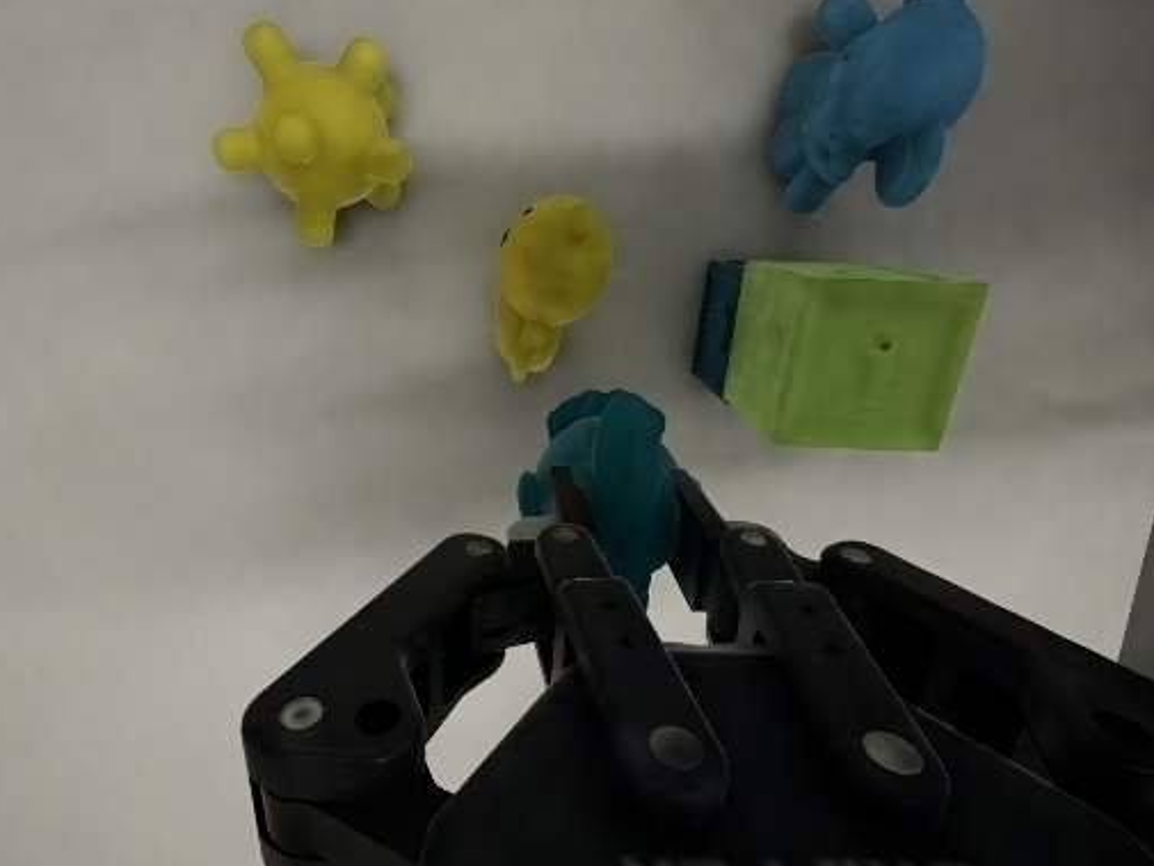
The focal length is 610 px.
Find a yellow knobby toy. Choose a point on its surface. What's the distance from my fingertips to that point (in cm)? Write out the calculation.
Where the fingertips would meet: at (615, 497), depth ≈ 17.0 cm
Yellow knobby toy: at (337, 133), depth ≈ 21.5 cm
Forward = object depth − fingertip depth = 21.5 − 17.0 = 4.5 cm
Right of the fingertips ≈ -9.0 cm
Down from the fingertips ≈ -12.6 cm
Total distance = √(forward² + right² + down²) = √(4.5² + (-9.0)² + (-12.6)²) = 16.1 cm
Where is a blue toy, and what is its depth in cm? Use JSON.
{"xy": [860, 99], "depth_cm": 18.8}
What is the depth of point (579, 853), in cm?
6.5
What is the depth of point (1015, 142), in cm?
26.0
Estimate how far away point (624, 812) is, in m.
0.069
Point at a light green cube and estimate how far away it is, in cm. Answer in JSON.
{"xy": [835, 346], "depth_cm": 18.6}
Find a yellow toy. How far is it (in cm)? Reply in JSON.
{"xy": [533, 266], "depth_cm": 20.8}
